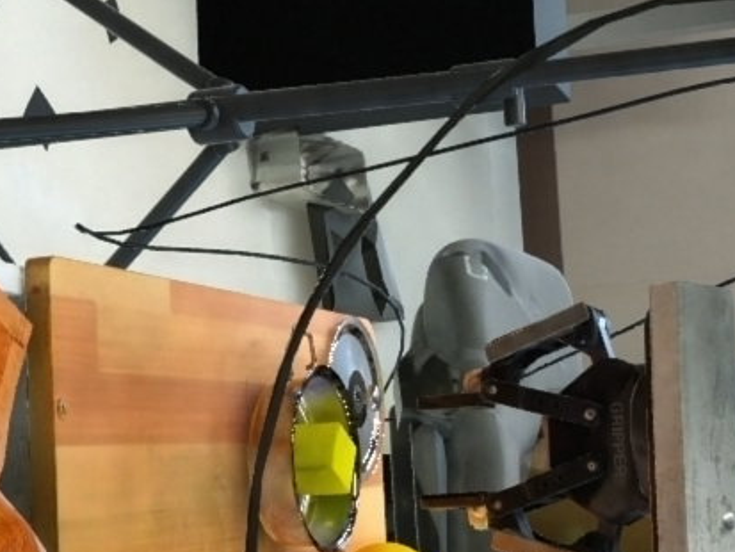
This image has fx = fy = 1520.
Do you think the surface at (235, 513) or the light stand at (226, 125) is closer to the camera?
The surface at (235, 513)
How far is the surface at (429, 424) from the light stand at (226, 125)?
Around 41 cm
Could you check which is nearer to the camera, the surface at (333, 374) or the surface at (153, 289)?
The surface at (153, 289)
The surface at (429, 424): more than 300 cm from the lens or not?
No
Is the surface at (130, 405) in excess of 100 cm from the lens?
No
So how far away from us is the surface at (299, 308) in this picture?
Around 86 cm
